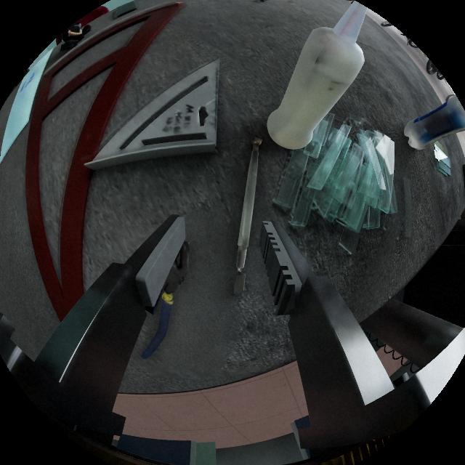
Q: quick check: the white water bottle at pixel (416, 143) left or right of the tool tip
A: right
Q: how far to strafe and how far to raise or lower to aim at the cream squeeze glue bottle at pixel (324, 75)
I need it in inches.
A: right 2.7 inches; up 3.9 inches
Q: To reach the grey speed square at pixel (183, 123), how far do I go left or right, up or down, forward or back? I need it in inches.
A: left 2.1 inches; up 2.9 inches; forward 5.8 inches
Q: The glass cutter at pixel (245, 225) - right of the hand or not? Answer yes or no.
A: yes
Q: Is the blue handled pliers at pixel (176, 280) to the gripper's left or to its right?
A: left
